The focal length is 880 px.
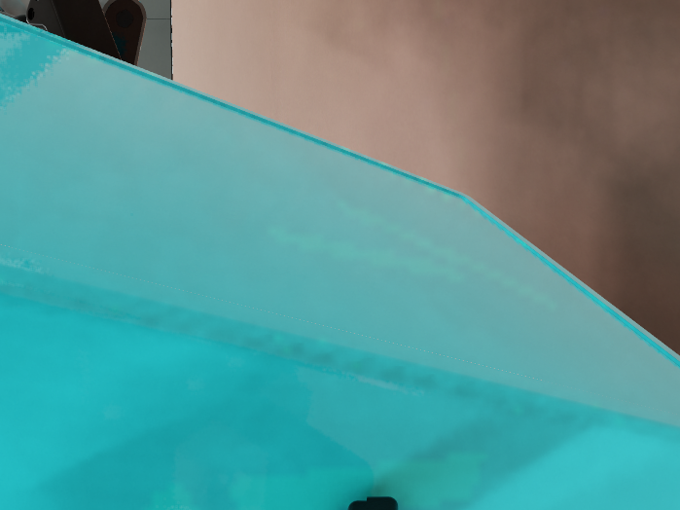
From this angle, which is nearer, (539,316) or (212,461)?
(212,461)

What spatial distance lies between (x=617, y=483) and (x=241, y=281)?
11.1 cm

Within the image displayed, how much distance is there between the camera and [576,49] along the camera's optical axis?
43.4 centimetres

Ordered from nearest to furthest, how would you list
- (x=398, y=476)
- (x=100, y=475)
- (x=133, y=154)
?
(x=100, y=475) < (x=398, y=476) < (x=133, y=154)

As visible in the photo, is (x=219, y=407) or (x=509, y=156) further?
(x=509, y=156)

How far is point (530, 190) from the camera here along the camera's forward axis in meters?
0.489

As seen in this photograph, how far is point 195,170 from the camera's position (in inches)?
10.04

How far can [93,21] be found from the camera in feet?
1.379

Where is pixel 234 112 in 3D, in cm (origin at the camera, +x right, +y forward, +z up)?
(-4.4, 37.0, 6.0)

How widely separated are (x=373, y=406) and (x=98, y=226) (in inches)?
2.61

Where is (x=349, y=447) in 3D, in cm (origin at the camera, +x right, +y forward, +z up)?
(0.2, 18.3, -3.9)

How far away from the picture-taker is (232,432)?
0.559 ft

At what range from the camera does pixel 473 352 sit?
214mm

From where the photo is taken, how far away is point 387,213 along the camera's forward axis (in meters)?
0.321

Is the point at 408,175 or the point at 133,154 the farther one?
the point at 408,175

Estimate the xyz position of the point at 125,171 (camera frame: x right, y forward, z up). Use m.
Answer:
(-0.053, 0.224, 0.021)

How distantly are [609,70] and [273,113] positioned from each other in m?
0.567

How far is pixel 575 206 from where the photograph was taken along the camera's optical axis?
45.0cm

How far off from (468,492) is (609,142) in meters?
0.262

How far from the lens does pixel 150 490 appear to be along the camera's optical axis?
0.550ft

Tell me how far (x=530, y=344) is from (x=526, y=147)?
263 millimetres

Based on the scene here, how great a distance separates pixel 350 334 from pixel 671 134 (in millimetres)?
250

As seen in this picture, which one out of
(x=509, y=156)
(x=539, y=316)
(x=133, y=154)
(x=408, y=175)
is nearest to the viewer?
(x=133, y=154)
